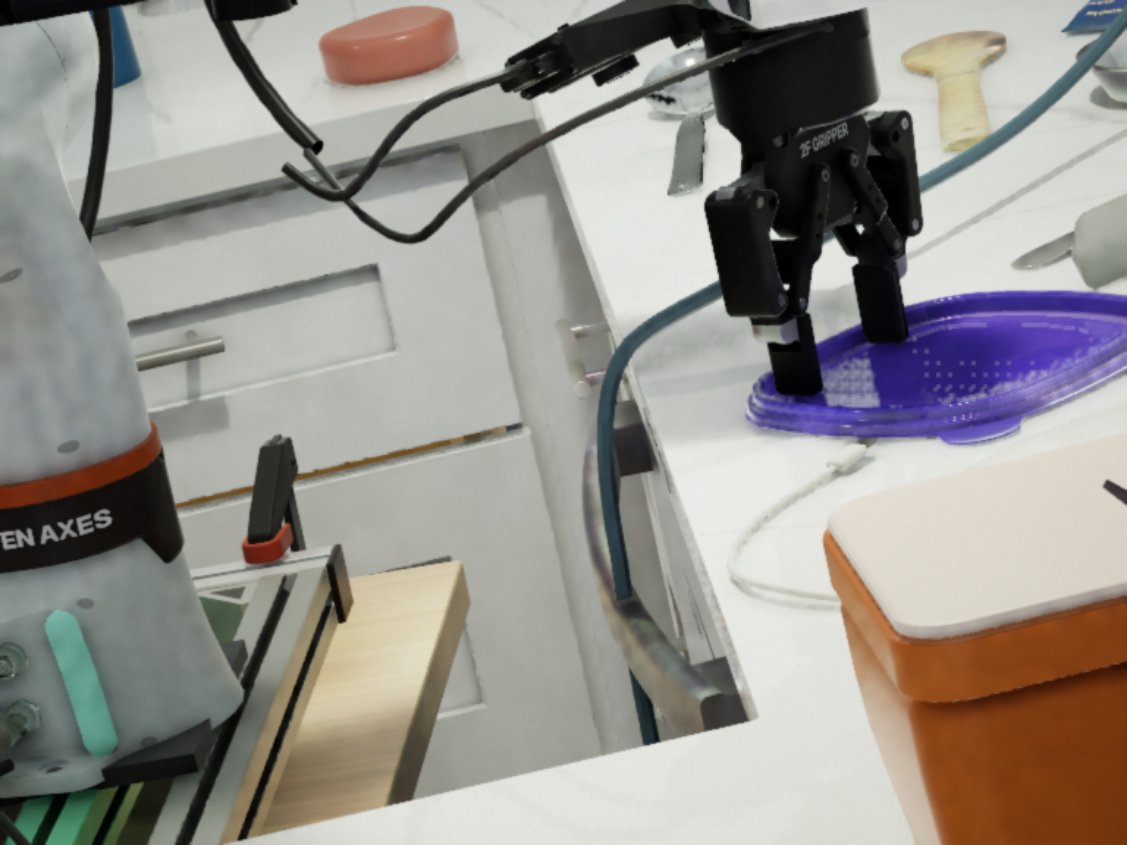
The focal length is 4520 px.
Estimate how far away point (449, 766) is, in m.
3.046
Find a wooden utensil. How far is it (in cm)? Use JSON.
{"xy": [963, 66], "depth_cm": 262.4}
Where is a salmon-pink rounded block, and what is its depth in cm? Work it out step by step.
Position in the image: (371, 56)
Endpoints: (321, 61), (456, 31)
Size in the image = √((456 − 321)² + (61 − 31)²) = 138 px
Actual size ≈ 9.2 cm
Distance = focal length × actual size / size in the image = 4520 × 9.2 / 138 = 301.3 cm
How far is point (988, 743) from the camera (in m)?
1.038
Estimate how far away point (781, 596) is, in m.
1.784
